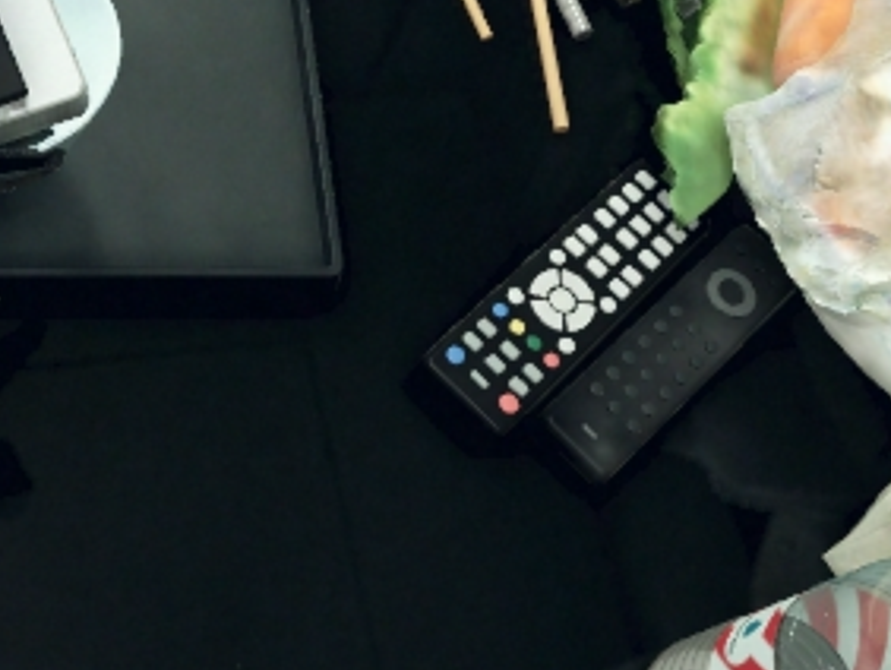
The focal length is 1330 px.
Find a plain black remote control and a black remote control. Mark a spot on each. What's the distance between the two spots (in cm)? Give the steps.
Plain black remote control: at (731, 301), depth ~ 61.7 cm
Black remote control: at (573, 267), depth ~ 60.3 cm
Gap in the image plane ~ 7.8 cm
Depth gap = 61.7 - 60.3 = 1.4 cm
Distance = sqrt(gap in the image plane**2 + depth gap**2) = sqrt(7.8**2 + 1.4**2) = 7.9 cm
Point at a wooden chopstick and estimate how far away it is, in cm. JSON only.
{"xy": [551, 83], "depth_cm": 66.2}
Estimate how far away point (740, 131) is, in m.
0.61
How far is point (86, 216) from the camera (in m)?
0.58
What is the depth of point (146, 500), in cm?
53.8
